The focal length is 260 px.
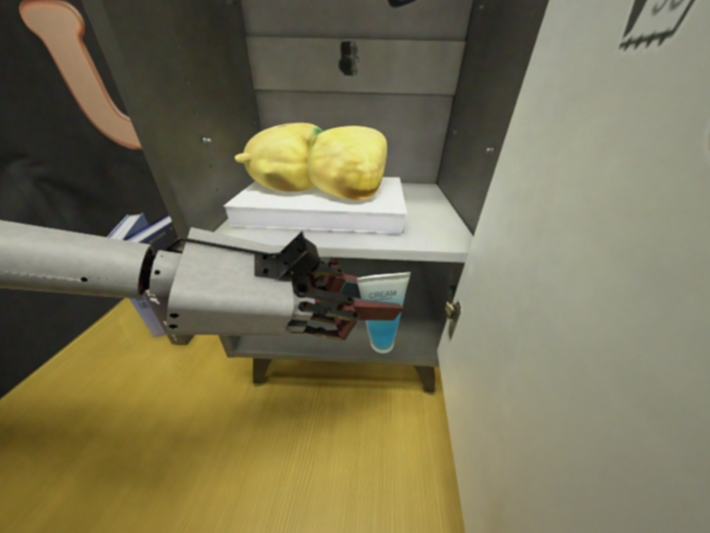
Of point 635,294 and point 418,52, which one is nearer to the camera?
point 635,294

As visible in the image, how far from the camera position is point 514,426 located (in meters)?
0.196

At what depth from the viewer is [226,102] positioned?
1.274 feet

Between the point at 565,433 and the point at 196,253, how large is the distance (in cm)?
26.1

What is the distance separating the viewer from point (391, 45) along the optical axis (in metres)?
0.440

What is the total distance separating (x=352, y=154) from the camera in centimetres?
33.5

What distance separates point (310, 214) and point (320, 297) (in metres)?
0.167

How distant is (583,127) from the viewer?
0.507 feet

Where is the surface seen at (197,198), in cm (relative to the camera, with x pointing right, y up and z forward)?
(-19.7, 8.4, 33.0)

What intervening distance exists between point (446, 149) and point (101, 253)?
0.535 metres

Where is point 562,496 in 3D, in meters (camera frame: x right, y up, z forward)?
(0.114, -0.126, 0.143)

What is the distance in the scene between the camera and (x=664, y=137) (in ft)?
0.355

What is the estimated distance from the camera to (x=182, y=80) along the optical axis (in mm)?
295

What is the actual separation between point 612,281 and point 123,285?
0.279m

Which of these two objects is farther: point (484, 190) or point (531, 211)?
point (484, 190)

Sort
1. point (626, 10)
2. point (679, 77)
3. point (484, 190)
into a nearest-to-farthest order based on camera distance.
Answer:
point (679, 77)
point (626, 10)
point (484, 190)

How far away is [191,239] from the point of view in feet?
0.660
